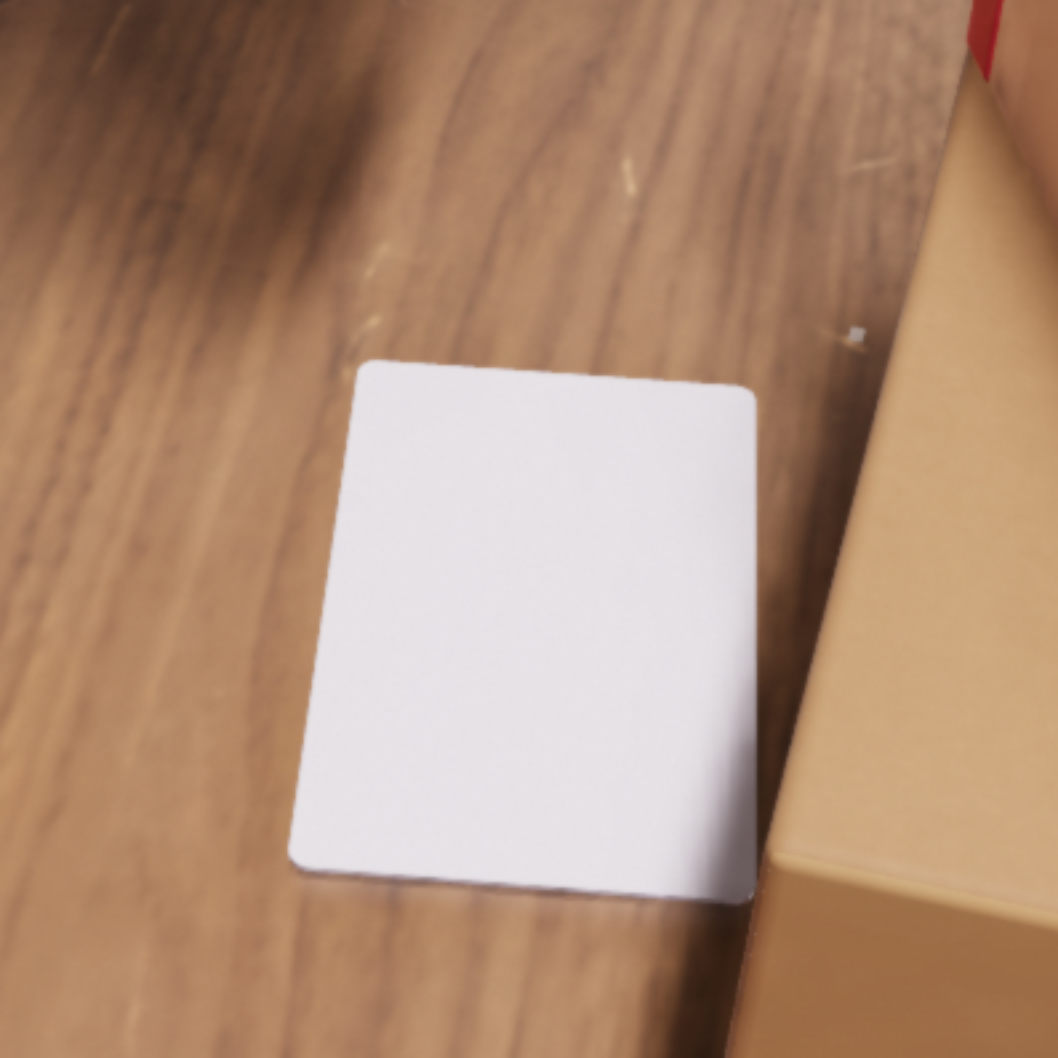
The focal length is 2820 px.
Could you tell me the width of the white card at [560, 707]?
1) 2.5 cm
2) 5.4 cm
3) 11.6 cm
4) 1.2 cm
2

Range to the white card at [560, 707]?
1) 34.2 cm
2) 16.1 cm
1

